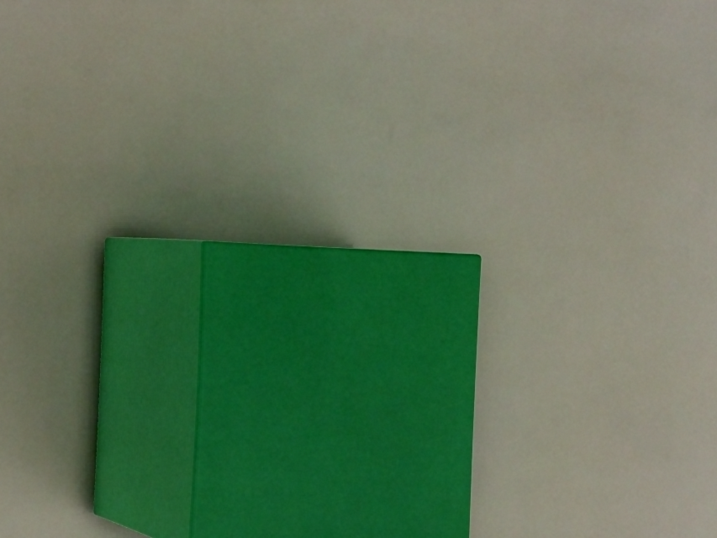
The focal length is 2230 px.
Measured from the camera, the surface at [7, 422] is 390 millimeters away.
Looking through the camera, the surface at [439, 76] is about 423 millimeters away.
A straight line from the surface at [7, 422] to the surface at [80, 305] would be 24 millimeters long.
